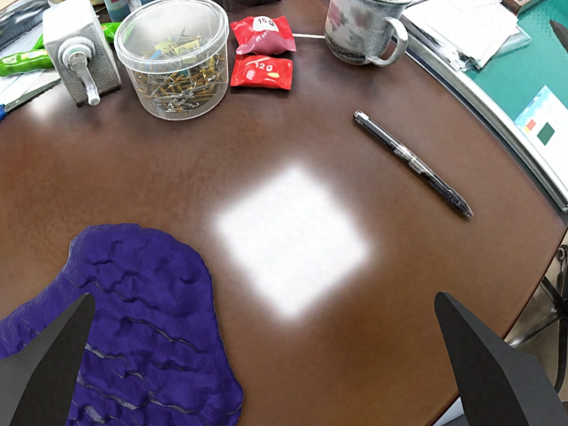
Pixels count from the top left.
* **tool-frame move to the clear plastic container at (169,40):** Left 2.8 inches, up 2.2 inches, forward 8.0 inches
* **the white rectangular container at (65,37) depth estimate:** 9.4 inches
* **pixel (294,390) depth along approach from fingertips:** 1.8 inches
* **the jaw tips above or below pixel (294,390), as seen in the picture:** Above
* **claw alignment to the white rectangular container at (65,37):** Left 6.6 inches, up 2.8 inches
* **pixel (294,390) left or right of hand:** Right
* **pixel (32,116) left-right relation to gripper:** Left
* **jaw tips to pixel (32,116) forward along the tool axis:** 9.7 inches
